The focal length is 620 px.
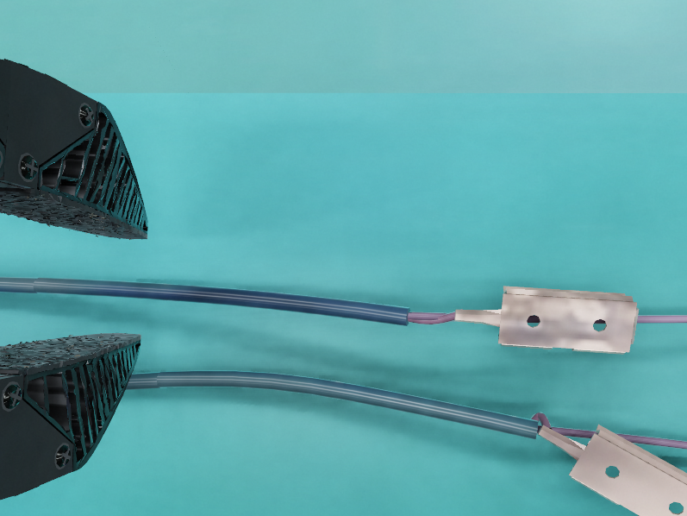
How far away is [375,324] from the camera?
8.13 inches

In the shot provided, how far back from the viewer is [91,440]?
15.4 cm

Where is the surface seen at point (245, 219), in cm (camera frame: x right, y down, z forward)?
(-3.4, -1.3, 21.5)

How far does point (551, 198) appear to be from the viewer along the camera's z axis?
201 millimetres

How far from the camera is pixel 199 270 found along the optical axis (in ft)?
0.71

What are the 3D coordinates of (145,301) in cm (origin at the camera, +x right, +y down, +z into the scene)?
(-6.8, 1.5, 21.9)

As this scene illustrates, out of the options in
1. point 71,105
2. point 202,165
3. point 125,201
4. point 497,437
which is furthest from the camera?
point 202,165

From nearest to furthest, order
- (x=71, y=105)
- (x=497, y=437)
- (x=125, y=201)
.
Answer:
1. (x=71, y=105)
2. (x=125, y=201)
3. (x=497, y=437)

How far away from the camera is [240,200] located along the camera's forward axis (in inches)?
8.51

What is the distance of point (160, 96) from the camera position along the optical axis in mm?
223

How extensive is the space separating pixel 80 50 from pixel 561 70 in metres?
0.17

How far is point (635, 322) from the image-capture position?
168 millimetres

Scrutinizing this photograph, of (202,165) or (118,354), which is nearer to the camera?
(118,354)

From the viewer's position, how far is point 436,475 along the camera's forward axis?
200mm

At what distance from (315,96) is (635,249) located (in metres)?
0.12

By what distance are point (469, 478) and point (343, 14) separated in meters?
0.16

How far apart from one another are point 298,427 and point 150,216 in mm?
89

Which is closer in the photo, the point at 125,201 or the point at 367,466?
the point at 125,201

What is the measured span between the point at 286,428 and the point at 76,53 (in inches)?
6.01

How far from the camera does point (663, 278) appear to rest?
0.19 m

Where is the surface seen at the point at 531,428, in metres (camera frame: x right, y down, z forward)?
(0.054, 0.049, 0.178)

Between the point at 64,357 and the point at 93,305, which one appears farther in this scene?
the point at 93,305
